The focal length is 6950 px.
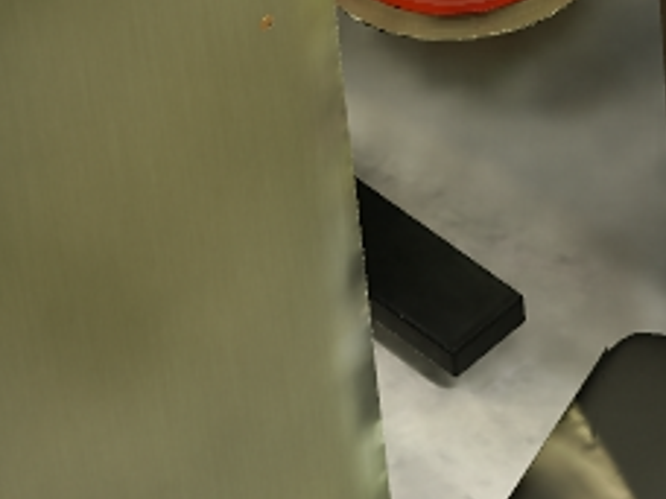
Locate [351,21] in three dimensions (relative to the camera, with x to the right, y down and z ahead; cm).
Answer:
(1.3, -15.8, 482.6)

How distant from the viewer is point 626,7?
4815 mm

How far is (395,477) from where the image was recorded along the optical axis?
4563 mm

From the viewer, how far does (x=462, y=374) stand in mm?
4615

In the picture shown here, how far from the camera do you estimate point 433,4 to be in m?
4.761

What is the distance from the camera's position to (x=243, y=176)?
12.771 ft

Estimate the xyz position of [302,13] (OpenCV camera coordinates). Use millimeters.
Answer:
(-17, -131, 3845)

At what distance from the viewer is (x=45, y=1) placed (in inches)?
144.07

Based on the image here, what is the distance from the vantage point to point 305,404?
13.369 ft

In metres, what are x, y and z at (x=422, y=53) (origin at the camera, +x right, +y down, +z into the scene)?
(0.062, -0.135, 4.802)

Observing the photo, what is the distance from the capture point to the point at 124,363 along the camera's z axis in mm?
3907

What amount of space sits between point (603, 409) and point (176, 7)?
12.78 inches

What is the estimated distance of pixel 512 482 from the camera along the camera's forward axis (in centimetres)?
455.3
